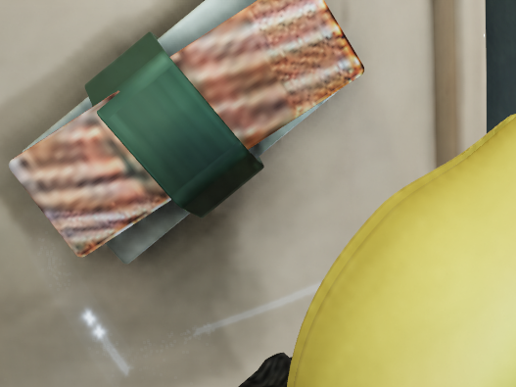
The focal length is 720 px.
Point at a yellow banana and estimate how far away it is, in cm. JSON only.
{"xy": [509, 234], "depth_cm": 9.0}
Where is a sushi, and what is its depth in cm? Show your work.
Pixel: (185, 148)
Edges: (132, 45), (245, 183)
Span in pixels = sqrt((245 - 132)^2 + (183 - 45)^2) = 178 px
Actual span: about 3.9 cm
Depth = focal length * actual span / span in pixels = 720 * 3.9 / 178 = 15.8 cm
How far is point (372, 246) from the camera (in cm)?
9.7
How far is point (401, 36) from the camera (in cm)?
19.2
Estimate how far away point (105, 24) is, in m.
0.179
